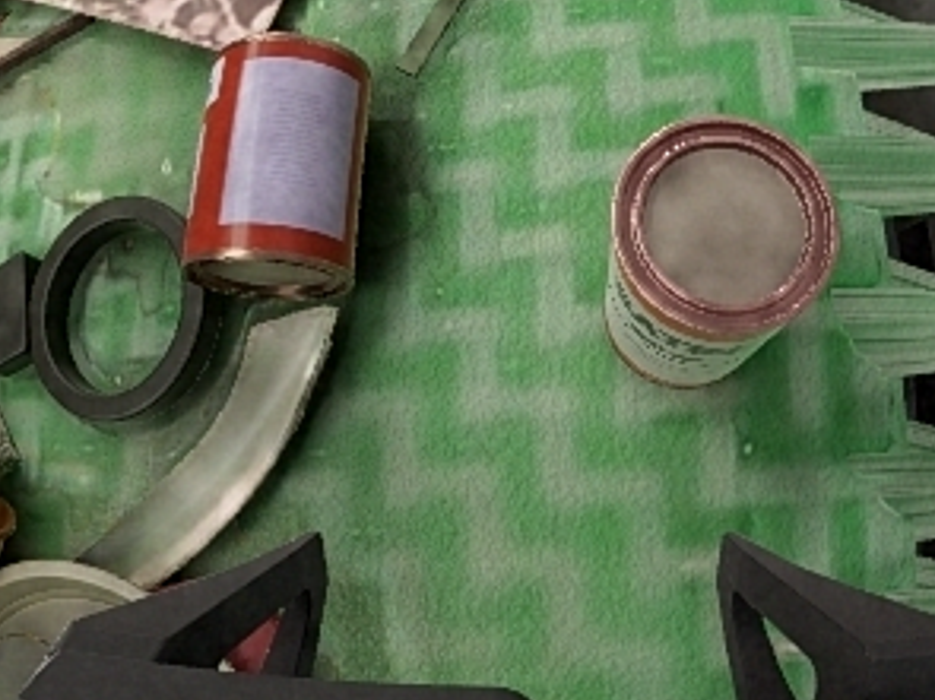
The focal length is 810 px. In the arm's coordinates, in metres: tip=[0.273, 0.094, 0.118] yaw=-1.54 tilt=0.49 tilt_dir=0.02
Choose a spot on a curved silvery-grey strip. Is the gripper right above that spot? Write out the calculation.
Curved silvery-grey strip: pixel (226, 467)
Spot straight below the gripper: (524, 505)
Offset right in the image ≈ -0.135 m
Offset up in the image ≈ 0.014 m
Image right, in the arm's axes = (cos(yaw), sin(yaw)) = (cos(-1.54), sin(-1.54)) = (0.031, -1.000)
Image up, in the arm's axes = (-sin(yaw), cos(yaw)) = (1.000, 0.031)
Move = offset right × image right + offset up × image up = -0.135 × (0.031, -1.000) + 0.014 × (1.000, 0.031) = (0.010, 0.135) m
Target = tip + move = (0.273, 0.094) + (0.010, 0.135) = (0.283, 0.229) m
Length of the move = √(0.010² + 0.135²) = 0.135 m
Lined up (within 0.02 m)? 0.135 ≥ 0.02, so no
